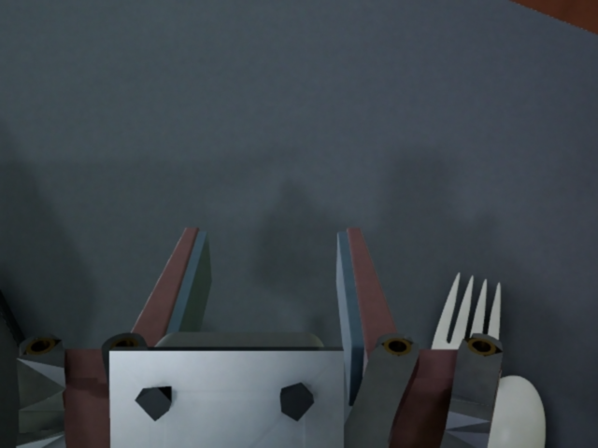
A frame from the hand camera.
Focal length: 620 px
camera to the white plastic fork near column 439, row 337 distance pls
A. 0.169 m B. 0.266 m
B. 0.266 m
how far the white plastic fork near column 439, row 337 from the point at column 499, row 140
A. 0.100 m B. 0.635 m C. 0.342 m D. 0.185 m
A. 0.100 m
distance from camera to the point at column 559, row 140?
A. 0.291 m B. 0.453 m
A. 0.291 m
